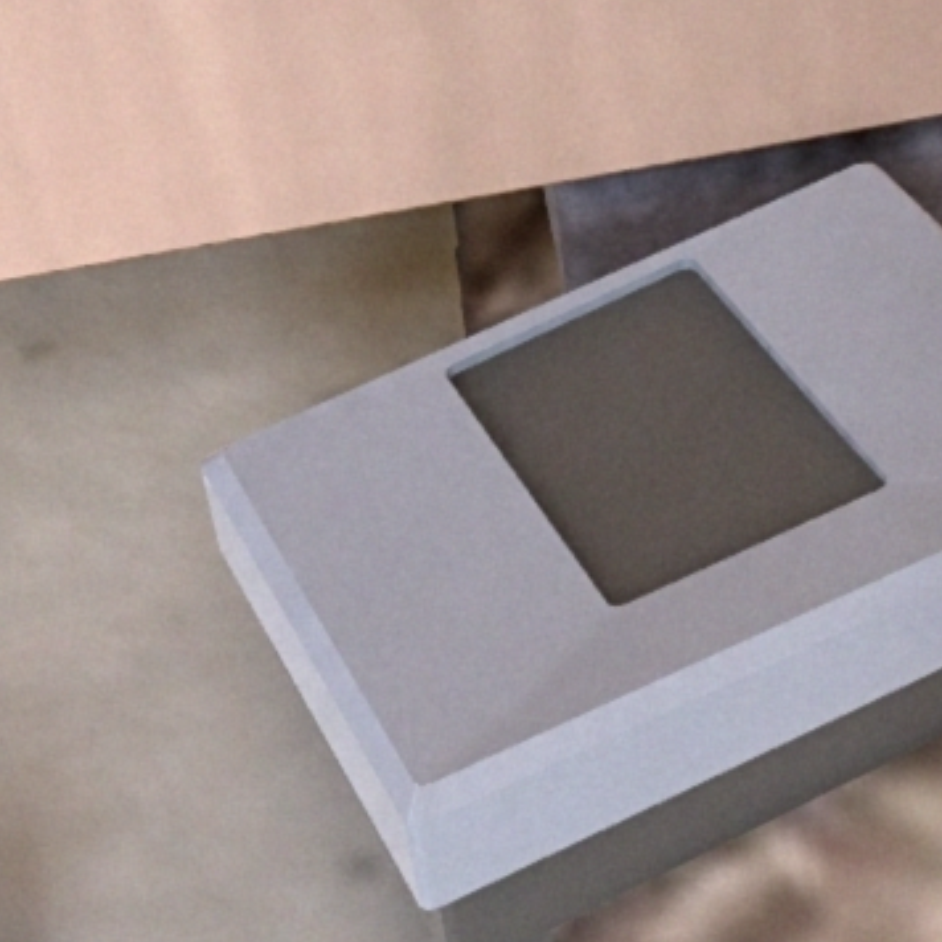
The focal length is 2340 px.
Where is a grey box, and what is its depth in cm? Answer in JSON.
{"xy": [501, 535], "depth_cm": 33.2}
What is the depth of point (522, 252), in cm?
44.1
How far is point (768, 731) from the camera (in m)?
0.328
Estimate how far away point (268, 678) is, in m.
0.378
